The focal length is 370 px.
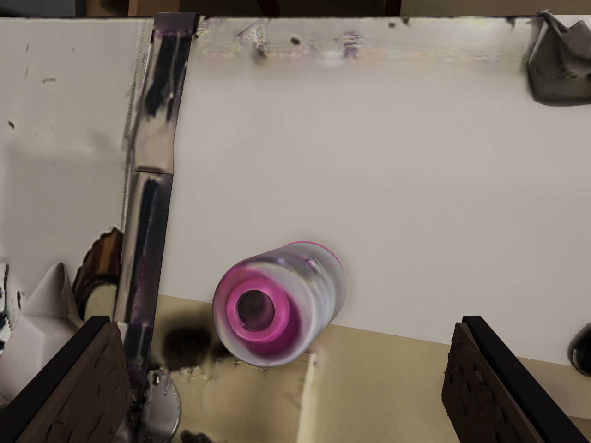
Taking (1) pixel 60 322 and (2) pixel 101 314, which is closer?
(1) pixel 60 322

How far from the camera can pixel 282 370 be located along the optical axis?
0.898 ft

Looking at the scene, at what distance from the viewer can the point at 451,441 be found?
0.25 metres

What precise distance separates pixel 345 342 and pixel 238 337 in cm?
12.5

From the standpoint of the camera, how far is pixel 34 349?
0.808 feet

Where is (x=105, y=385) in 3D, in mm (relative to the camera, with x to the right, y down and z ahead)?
(-41, 36, 81)

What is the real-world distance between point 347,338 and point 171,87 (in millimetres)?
242

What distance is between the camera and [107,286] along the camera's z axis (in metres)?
0.31

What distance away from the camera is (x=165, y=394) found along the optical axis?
290mm

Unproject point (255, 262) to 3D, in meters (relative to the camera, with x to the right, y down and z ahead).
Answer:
(-0.018, 0.018, 0.164)

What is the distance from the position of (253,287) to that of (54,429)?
0.10m

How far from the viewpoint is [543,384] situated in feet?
0.79

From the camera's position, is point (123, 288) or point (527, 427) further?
point (123, 288)

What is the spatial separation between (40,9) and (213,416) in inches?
29.21

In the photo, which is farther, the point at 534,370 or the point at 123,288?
the point at 123,288

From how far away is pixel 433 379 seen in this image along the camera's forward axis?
0.25 m

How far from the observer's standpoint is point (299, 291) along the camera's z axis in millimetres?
159
